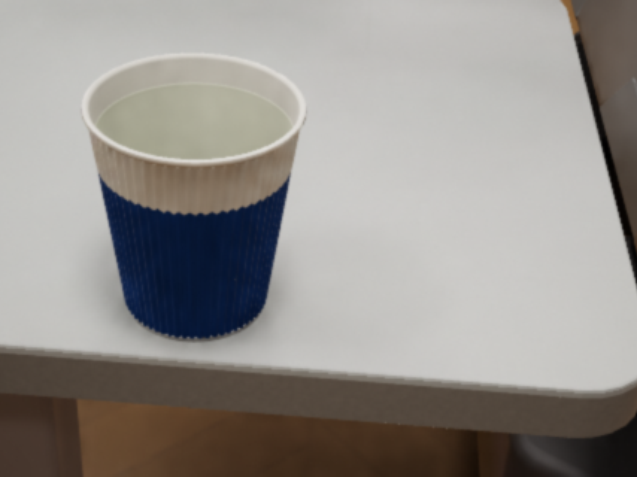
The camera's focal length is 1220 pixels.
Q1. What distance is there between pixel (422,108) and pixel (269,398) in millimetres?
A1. approx. 210 mm

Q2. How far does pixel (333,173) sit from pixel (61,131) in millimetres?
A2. approx. 129 mm

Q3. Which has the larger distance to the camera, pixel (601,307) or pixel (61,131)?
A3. pixel (61,131)

